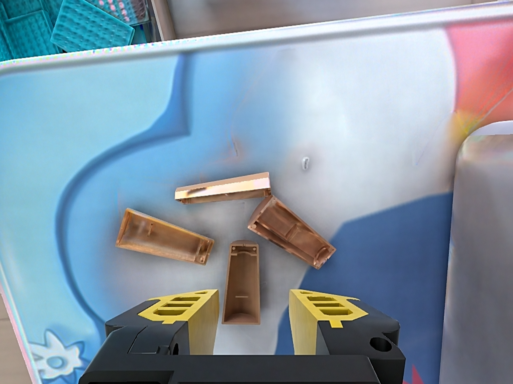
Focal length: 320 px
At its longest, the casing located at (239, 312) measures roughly 49 mm.
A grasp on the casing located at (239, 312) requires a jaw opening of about 18 mm.
